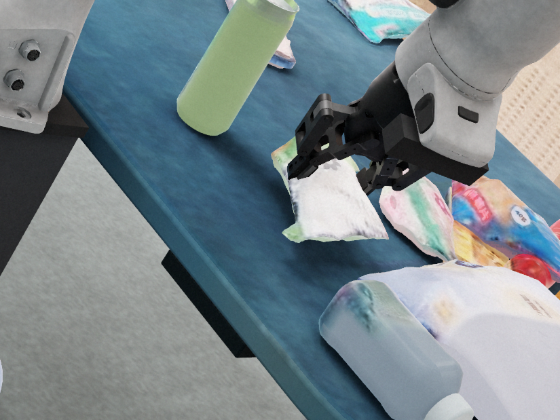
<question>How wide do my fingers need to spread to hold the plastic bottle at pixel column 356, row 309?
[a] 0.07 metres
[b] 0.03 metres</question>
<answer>a</answer>
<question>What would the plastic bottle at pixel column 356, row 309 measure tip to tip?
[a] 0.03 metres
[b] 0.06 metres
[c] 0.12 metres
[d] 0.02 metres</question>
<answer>c</answer>
